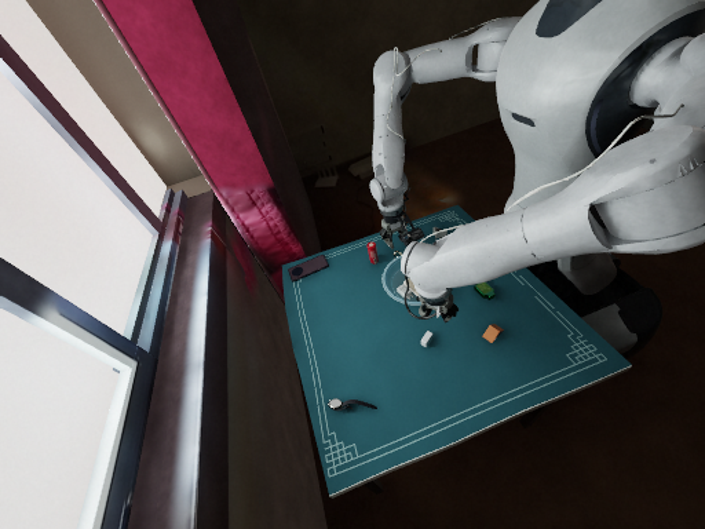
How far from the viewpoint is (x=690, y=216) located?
28.5cm

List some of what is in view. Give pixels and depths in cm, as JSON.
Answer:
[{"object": "phone", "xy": [317, 266], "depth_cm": 115.2}]

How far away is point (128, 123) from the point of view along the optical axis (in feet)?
3.914

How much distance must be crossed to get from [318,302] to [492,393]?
0.597 meters

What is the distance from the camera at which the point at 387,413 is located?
750 mm

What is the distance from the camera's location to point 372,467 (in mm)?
681

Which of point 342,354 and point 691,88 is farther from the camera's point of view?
point 342,354

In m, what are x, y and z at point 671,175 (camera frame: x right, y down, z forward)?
(0.303, -0.084, 0.275)

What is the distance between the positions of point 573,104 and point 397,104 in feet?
1.479

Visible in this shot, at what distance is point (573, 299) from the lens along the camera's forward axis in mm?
1179

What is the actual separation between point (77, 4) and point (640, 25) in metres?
1.516

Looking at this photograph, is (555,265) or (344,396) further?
(555,265)

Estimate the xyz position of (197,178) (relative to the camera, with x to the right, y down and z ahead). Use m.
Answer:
(-0.749, -0.416, 1.396)

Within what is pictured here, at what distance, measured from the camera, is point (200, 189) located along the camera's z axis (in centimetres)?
131.0

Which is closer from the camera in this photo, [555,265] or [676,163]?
[676,163]

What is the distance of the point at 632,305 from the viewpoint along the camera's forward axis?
1128 mm

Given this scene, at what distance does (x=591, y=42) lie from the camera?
19.03 inches

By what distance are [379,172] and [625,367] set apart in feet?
2.733
